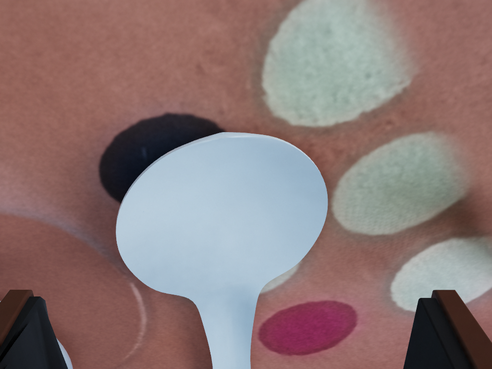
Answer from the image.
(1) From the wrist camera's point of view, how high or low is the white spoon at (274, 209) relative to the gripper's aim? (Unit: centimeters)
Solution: up: 0.5
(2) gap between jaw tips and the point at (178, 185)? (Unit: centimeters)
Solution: 4.1
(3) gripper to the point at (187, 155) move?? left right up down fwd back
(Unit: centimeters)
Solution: left: 1.0, then up: 3.0, then forward: 2.7
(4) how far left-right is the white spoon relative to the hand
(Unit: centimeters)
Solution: right: 1.1
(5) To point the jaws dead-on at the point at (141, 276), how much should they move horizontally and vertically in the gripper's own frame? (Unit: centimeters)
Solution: left: 2.6, then down: 1.1
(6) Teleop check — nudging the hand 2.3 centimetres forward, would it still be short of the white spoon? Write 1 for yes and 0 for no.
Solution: 1
